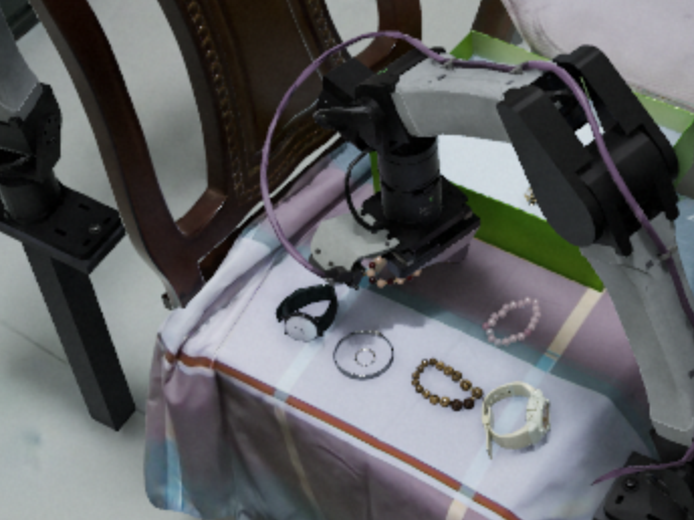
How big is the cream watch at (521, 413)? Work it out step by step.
Actual size ≈ 6.5 cm
Opposite edges: (484, 426), (550, 404)
Size in the image = √((550 − 484)² + (426 − 404)²) = 70 px
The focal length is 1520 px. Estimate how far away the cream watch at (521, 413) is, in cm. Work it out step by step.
Depth = focal length × actual size ÷ size in the image = 1520 × 6.5 ÷ 70 = 141.1 cm
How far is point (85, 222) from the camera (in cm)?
163.1
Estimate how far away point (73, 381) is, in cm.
201.5
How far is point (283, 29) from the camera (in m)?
1.497
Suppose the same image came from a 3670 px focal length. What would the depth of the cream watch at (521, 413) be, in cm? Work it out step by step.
Depth = focal length × actual size ÷ size in the image = 3670 × 6.5 ÷ 70 = 340.8 cm
